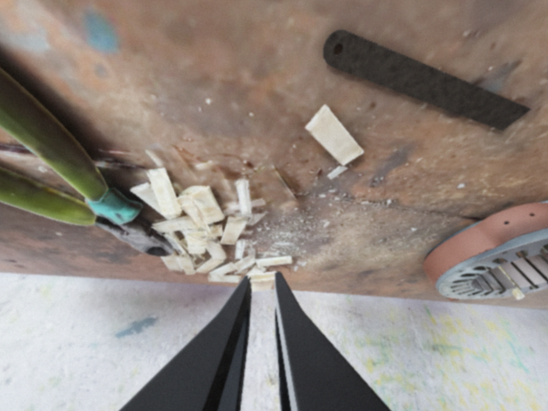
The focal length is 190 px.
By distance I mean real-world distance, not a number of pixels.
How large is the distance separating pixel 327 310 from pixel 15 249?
41.9 centimetres

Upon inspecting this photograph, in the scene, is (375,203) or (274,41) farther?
(375,203)

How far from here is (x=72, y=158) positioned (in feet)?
0.328

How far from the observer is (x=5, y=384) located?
203mm

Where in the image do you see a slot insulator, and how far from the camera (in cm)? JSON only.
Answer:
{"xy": [260, 277], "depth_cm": 10.1}

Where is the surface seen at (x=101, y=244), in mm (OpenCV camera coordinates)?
(-173, 39, 186)

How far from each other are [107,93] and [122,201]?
0.234 ft

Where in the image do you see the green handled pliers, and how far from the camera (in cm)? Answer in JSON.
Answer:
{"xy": [16, 117], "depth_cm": 8.1}

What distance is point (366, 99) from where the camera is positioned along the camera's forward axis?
9.7 cm

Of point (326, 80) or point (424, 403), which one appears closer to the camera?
point (326, 80)

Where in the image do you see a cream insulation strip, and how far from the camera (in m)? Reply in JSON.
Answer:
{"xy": [346, 152], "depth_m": 0.114}

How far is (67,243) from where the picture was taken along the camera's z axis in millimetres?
183

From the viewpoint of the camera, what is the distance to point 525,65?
8.9 centimetres

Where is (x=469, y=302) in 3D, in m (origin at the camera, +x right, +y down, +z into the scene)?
(0.332, 0.165, 0.333)

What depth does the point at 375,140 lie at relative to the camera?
0.372 feet

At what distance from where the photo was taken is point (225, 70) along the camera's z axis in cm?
8.7

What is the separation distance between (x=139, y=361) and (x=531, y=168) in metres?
0.426

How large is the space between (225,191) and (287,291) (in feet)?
0.288

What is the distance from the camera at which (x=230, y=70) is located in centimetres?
8.7

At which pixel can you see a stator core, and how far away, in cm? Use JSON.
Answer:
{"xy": [520, 229], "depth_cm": 14.4}

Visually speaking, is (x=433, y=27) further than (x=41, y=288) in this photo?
No
